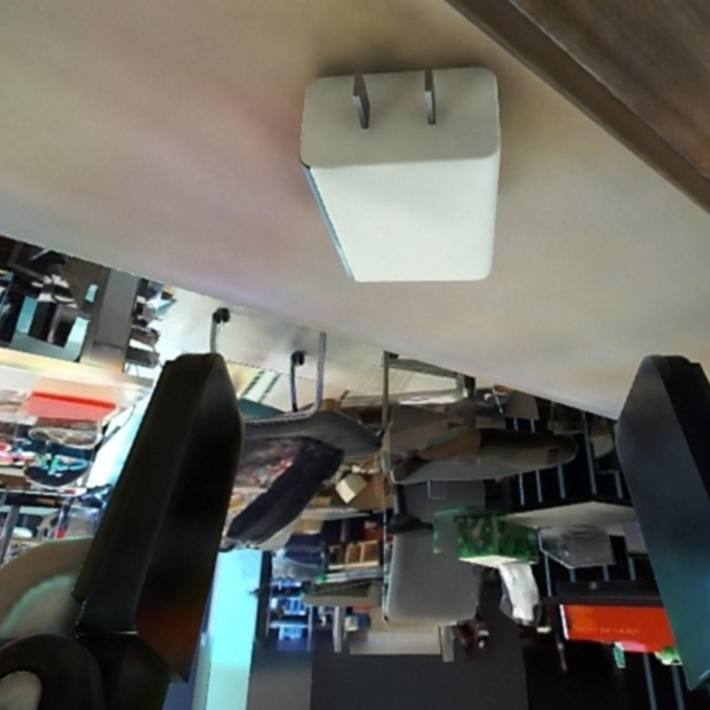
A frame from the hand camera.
Camera distance of the white charger at column 428, row 165?
[A] 3.4 centimeters
[B] 6.0 centimeters
[C] 10.6 centimeters
[D] 18.6 centimeters

[C]

Can you tell how far the office chair at column 458, row 459 is from the camera?
[A] 139.3 centimeters
[B] 195.8 centimeters
[C] 99.0 centimeters

[B]

Depth reading at point column 512, row 374?
[A] 55.5 centimeters
[B] 29.4 centimeters

[B]

Point column 162, row 201 nearer to the lens than point column 68, row 611?
[A] Yes
[B] No

[B]

